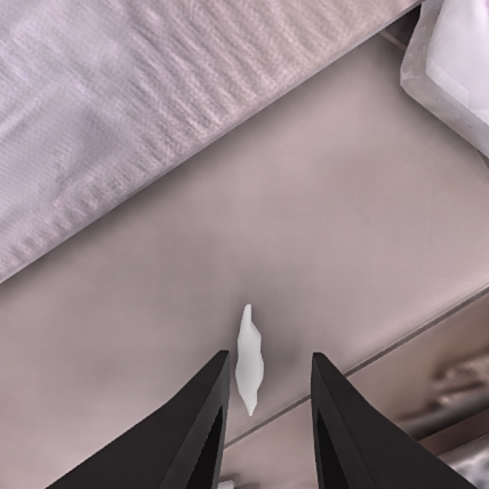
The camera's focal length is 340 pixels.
In this image, pixel (88, 401) sits on the gripper's left.
The forward distance from the fingertips along the approach axis to pixel (88, 401) is 10 millimetres.
In the end effector's own frame, reaching pixel (240, 287) takes a move of 9 millimetres to the left, 22 millimetres up and 9 millimetres forward.
